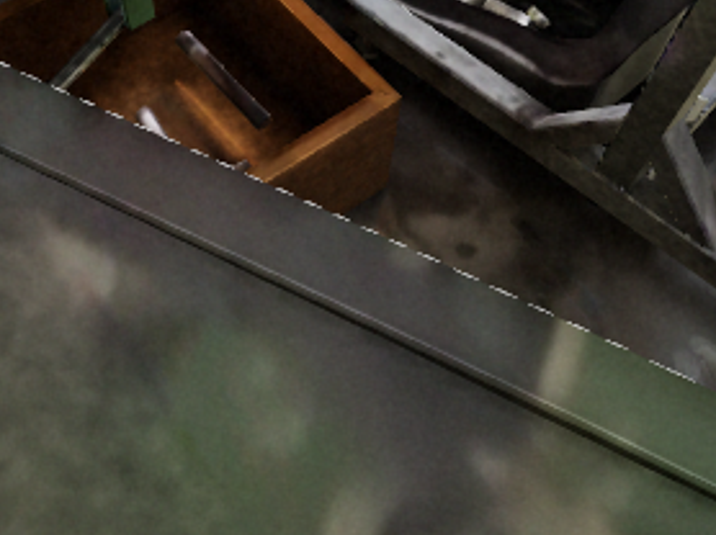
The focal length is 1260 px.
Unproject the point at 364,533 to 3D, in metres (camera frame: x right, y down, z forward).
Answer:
(0.002, 0.091, 0.444)

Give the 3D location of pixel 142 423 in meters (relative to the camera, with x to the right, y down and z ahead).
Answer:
(-0.077, 0.055, 0.451)

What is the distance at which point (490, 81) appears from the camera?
3.478ft

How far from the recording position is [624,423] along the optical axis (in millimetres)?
475

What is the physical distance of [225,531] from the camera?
1.432ft

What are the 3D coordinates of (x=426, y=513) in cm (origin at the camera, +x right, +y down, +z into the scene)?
(2.3, 8.5, 45.2)

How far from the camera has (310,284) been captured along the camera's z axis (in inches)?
19.10

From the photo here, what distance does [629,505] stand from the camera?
1.528ft

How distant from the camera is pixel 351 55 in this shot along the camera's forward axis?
0.97m

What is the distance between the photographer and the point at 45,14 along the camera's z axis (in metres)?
0.97

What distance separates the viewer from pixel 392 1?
1.09 meters

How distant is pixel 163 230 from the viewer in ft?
1.61
